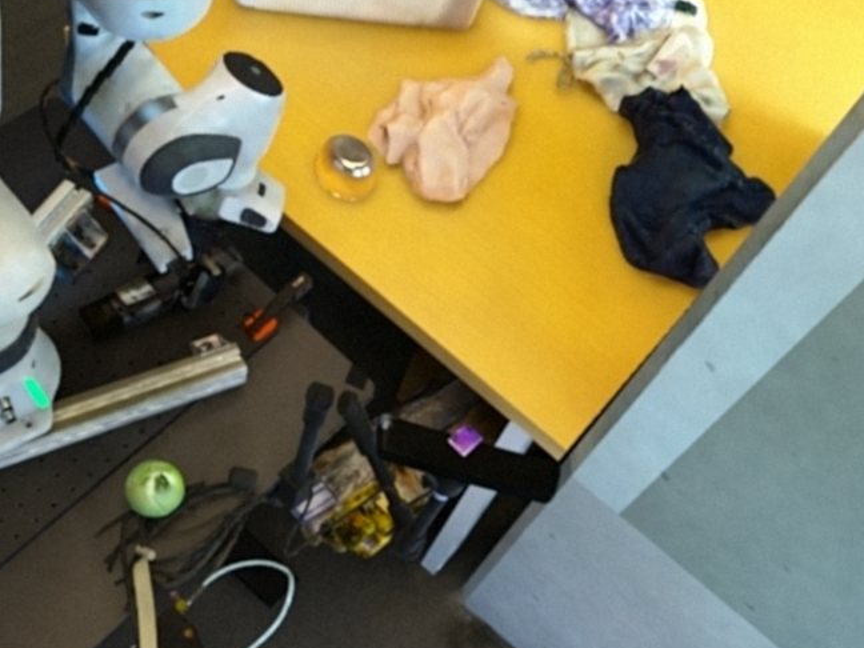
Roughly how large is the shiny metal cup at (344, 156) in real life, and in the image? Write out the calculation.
True span ≈ 8.6 cm
Edges: (344, 134), (344, 198)
Span in the image = 198 - 134 = 64 px
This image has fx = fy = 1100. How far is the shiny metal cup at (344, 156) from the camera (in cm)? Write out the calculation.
Depth = focal length * true span / span in the image = 1100 * 8.6 / 64 = 147.8 cm
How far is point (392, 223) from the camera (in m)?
1.515
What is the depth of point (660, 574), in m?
1.504
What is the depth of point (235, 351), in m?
1.318
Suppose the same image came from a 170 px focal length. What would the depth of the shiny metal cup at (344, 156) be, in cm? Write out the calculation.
Depth = focal length * true span / span in the image = 170 * 8.6 / 64 = 22.8 cm
